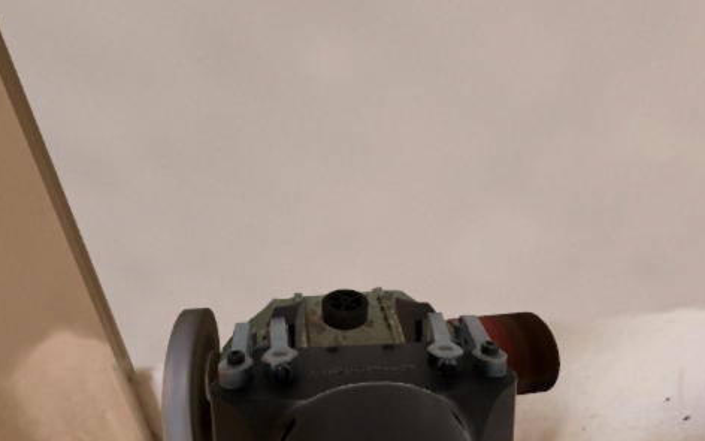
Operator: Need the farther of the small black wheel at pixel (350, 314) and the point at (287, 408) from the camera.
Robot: the small black wheel at pixel (350, 314)
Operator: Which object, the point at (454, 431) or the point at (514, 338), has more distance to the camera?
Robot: the point at (514, 338)
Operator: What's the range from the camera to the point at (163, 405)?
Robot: 268mm
